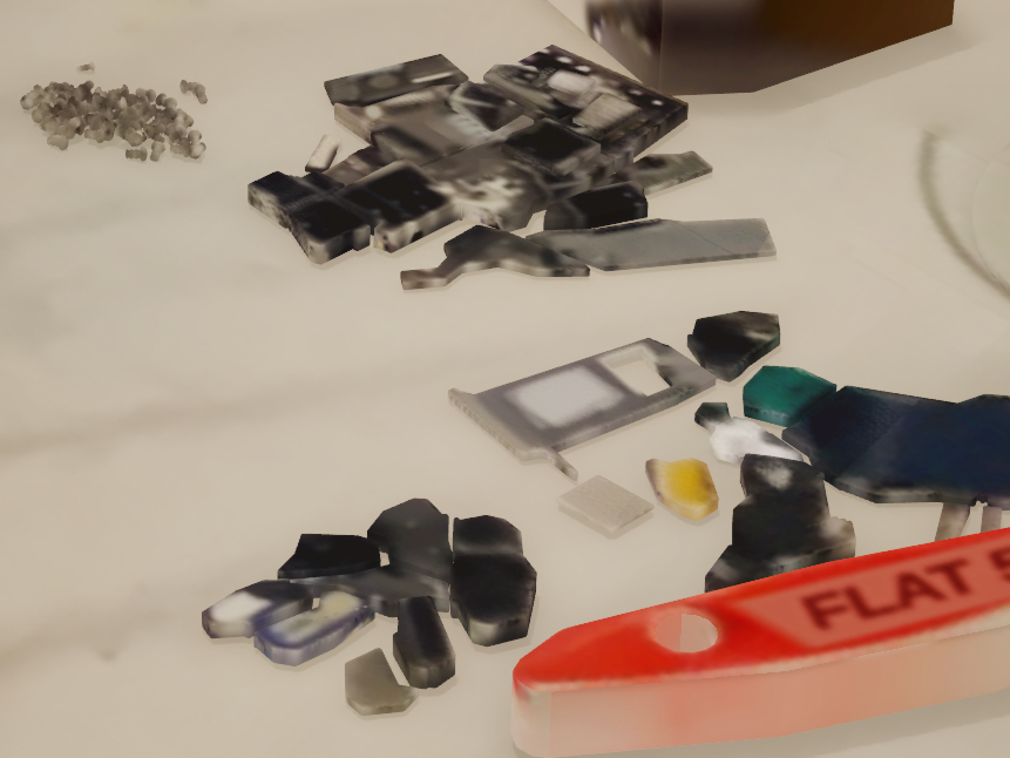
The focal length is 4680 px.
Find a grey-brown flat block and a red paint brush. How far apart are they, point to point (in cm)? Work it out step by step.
Grey-brown flat block: at (424, 116), depth ~ 75.6 cm
Red paint brush: at (806, 637), depth ~ 62.9 cm
Gap across the image ~ 9.4 cm
Depth gap = 75.6 - 62.9 = 12.7 cm
Distance = sqrt(gap across the image**2 + depth gap**2) = sqrt(9.4**2 + 12.7**2) = 15.8 cm
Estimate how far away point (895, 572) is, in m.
0.64
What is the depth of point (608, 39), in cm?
78.0
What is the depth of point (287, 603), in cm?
64.7
